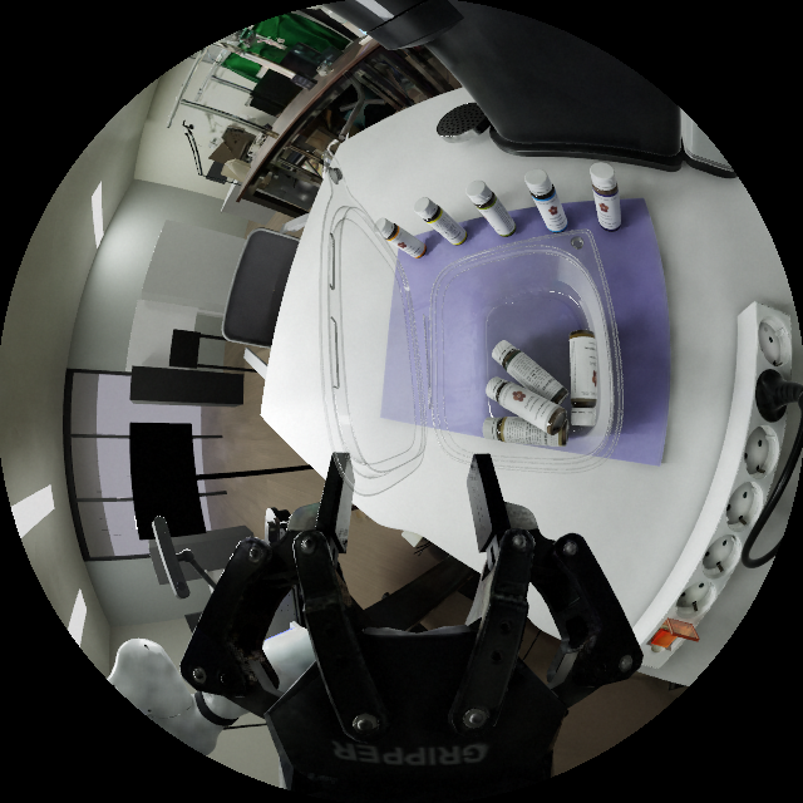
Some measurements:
(1) What is the remaining forward travel for the fingers to reach the white tube at (518, 370)?
(a) 2.9 cm (b) 11.5 cm (c) 23.0 cm (d) 5.7 cm
Solution: (b)
(2) Gripper tips nearest to pixel (501, 425) or pixel (605, 267)?
(a) pixel (605, 267) (b) pixel (501, 425)
Solution: (b)
(3) Is the white tube at (518, 370) to the gripper's left or to its right?
(a) left (b) right
Solution: (b)
(4) I need to center on pixel (605, 171). Shift left or right?
(a) right (b) left
Solution: (a)
(5) In the approach direction, what's the distance between the fingertips and pixel (605, 171)?
(a) 11.7 cm (b) 5.4 cm
Solution: (a)
